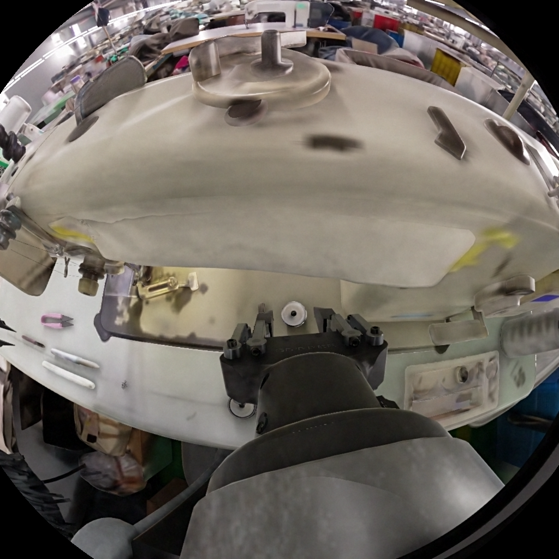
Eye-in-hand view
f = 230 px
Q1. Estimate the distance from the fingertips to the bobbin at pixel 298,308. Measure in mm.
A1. It measures 9 mm.

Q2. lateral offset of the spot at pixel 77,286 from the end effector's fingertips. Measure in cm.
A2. 34.3 cm to the left, approximately.

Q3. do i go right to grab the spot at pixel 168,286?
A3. No.

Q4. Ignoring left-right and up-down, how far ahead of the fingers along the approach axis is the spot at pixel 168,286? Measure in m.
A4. Roughly 0.036 m.

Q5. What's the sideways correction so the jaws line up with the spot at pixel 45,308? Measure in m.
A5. Probably 0.441 m to the left.

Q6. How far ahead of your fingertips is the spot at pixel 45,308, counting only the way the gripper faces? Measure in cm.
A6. Around 3.3 cm forward.

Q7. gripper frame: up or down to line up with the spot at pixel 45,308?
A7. Go down.

